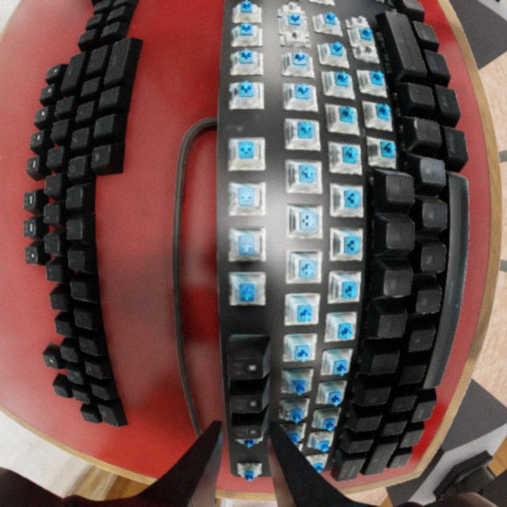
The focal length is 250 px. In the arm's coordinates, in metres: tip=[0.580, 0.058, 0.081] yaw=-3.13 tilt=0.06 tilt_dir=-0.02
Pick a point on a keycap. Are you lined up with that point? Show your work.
Keycap: at (77, 77)
Spot straight below the gripper: (246, 422)
Error right in the picture ≈ -0.111 m
Error up in the picture ≈ 0.196 m
Picture right, in the arm's axes = (cos(yaw), sin(yaw)) = (cos(-3.13), sin(-3.13)) = (-1.000, -0.012)
Picture up, in the arm's axes = (-sin(yaw), cos(yaw)) = (0.012, -1.000)
Move = error right × picture right + error up × picture up = -0.111 × (-1.000, -0.012) + 0.196 × (0.012, -1.000) = (0.113, -0.195) m
New position = tip + move = (0.580, 0.058) + (0.113, -0.195) = (0.693, -0.137) m
Length of the move = √(0.113² + (-0.195)²) = 0.225 m
Lined up (within 0.02 m)? 0.225 ≥ 0.02, so no
